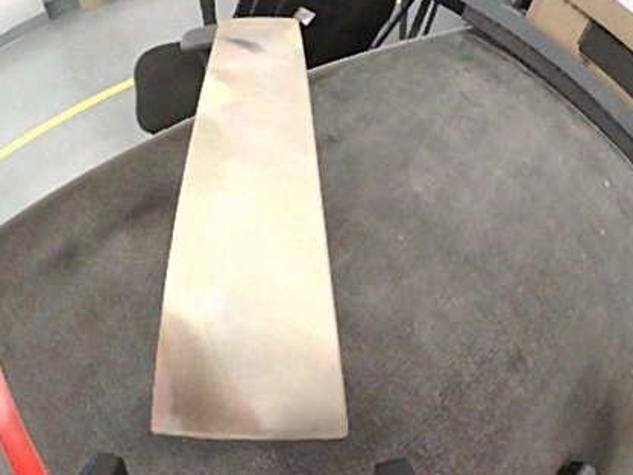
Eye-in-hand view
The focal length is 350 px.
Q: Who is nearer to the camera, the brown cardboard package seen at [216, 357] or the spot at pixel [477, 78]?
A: brown cardboard package seen at [216, 357]
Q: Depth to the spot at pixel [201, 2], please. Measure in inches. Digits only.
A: 41.1
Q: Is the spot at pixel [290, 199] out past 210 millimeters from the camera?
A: no
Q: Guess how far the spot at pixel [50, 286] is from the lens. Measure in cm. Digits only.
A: 23.4
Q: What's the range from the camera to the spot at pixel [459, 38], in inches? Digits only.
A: 22.4
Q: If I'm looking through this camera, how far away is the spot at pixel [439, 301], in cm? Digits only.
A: 28.6
